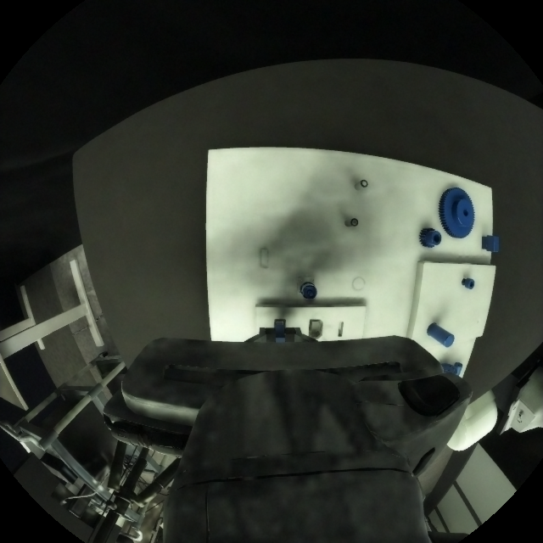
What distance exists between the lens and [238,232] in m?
0.220

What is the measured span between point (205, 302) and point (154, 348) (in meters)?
0.104

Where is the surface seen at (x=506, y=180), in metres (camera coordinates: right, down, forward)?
(0.384, -0.149, 0.203)

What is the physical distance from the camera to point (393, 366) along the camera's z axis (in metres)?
0.118

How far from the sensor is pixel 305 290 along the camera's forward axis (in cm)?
20.3

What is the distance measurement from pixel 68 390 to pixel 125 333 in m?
1.194

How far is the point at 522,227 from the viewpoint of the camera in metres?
0.215

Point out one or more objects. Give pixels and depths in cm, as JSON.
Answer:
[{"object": "large blue disc", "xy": [456, 226], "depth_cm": 20.5}, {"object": "small blue gear", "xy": [428, 241], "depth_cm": 20.6}, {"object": "cart", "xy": [91, 394], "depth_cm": 71.7}, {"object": "blue cylinder", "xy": [434, 328], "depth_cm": 21.1}]

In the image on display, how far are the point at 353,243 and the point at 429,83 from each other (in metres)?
0.278

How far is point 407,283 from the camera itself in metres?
0.226

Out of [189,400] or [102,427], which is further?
[102,427]

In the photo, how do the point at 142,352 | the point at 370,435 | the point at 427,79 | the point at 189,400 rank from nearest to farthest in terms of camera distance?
the point at 370,435, the point at 189,400, the point at 142,352, the point at 427,79

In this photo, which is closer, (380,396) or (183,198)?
(380,396)

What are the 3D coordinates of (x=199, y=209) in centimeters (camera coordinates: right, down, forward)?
(-7.5, -6.5, 22.2)

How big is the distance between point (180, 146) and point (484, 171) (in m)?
0.412

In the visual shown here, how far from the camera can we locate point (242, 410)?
0.201ft

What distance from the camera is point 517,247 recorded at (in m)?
0.221

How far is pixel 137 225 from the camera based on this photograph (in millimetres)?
225
